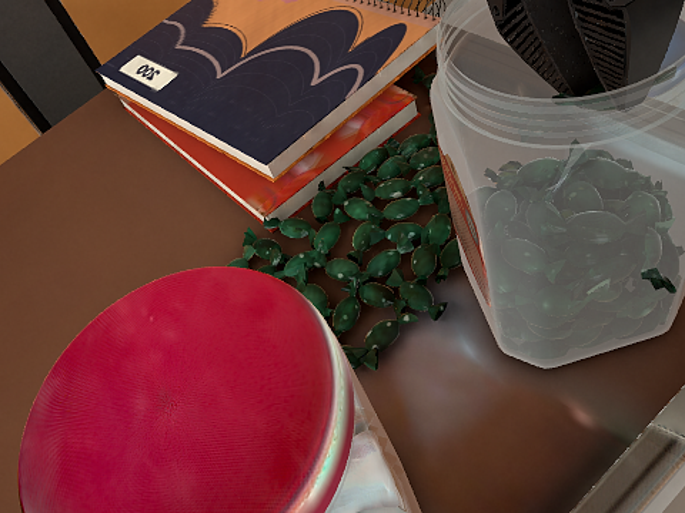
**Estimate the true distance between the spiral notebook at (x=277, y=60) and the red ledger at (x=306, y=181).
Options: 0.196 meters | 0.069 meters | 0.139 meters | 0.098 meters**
0.139 meters

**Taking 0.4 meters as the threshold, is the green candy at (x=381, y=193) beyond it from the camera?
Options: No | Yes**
Yes

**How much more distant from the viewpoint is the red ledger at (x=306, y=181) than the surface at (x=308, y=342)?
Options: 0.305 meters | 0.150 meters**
0.305 meters

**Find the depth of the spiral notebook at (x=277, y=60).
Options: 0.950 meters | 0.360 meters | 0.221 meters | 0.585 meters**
0.585 meters

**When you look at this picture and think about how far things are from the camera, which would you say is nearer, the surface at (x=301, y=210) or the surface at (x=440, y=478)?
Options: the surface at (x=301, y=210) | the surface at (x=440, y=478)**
the surface at (x=440, y=478)

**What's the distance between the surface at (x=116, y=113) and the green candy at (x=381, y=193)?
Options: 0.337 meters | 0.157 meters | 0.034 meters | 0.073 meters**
0.337 meters

